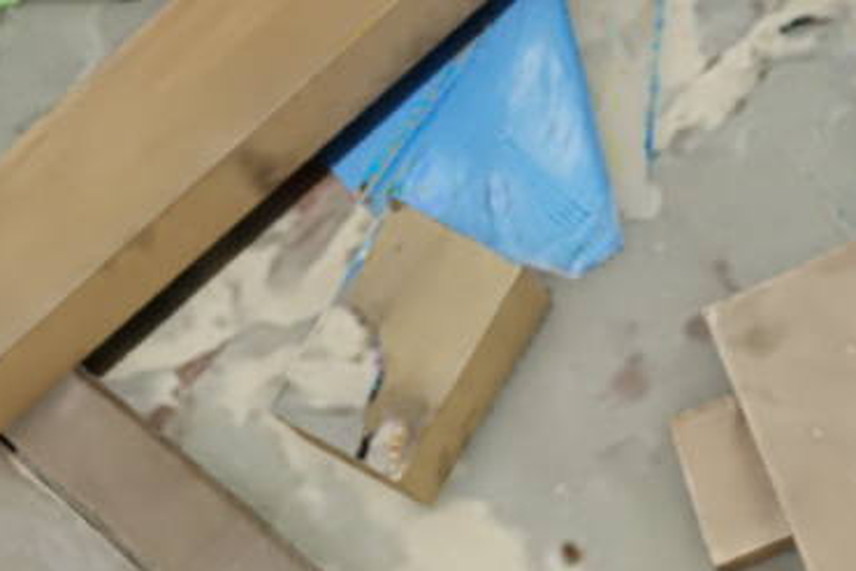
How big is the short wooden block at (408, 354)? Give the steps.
Real size ≈ 8.1 cm
Opposite edges: (345, 464), (475, 240)
Size in the image = √((475 − 345)² + (464 − 240)²) = 259 px
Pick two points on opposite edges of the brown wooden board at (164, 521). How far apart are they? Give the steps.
Real size ≈ 3.4 cm
Opposite edges: (136, 554), (206, 473)
Size in the image = √((206 − 136)² + (554 − 473)²) = 107 px
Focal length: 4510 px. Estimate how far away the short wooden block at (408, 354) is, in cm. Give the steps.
Depth = focal length × real size / size in the image = 4510 × 8.1 / 259 = 141.0 cm
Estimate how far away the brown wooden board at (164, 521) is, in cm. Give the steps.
Depth = focal length × real size / size in the image = 4510 × 3.4 / 107 = 143.3 cm
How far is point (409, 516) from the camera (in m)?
1.44
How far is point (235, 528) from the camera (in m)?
1.43
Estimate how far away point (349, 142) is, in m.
1.49
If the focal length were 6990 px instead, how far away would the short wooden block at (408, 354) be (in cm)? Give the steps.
Depth = focal length × real size / size in the image = 6990 × 8.1 / 259 = 218.6 cm
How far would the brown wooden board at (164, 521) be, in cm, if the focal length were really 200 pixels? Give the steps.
Depth = focal length × real size / size in the image = 200 × 3.4 / 107 = 6.4 cm
